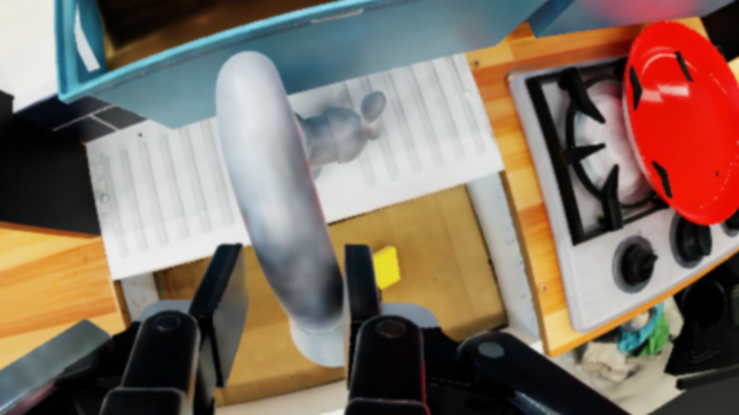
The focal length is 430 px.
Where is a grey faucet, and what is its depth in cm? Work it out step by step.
Pixel: (259, 147)
Endpoints: (243, 222), (319, 201)
Apparent span = sqrt((319 - 243)^2 + (222 - 201)^2) = 79 px
Real span ≈ 1.9 cm
Distance from the camera = focal length * real span / apparent span = 430 * 1.9 / 79 = 10.3 cm
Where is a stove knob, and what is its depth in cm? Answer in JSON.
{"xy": [699, 245], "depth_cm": 27.7}
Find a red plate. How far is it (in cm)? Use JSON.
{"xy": [674, 130], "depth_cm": 28.2}
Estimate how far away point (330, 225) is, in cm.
41.2
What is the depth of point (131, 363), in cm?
6.4
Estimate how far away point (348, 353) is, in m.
0.086
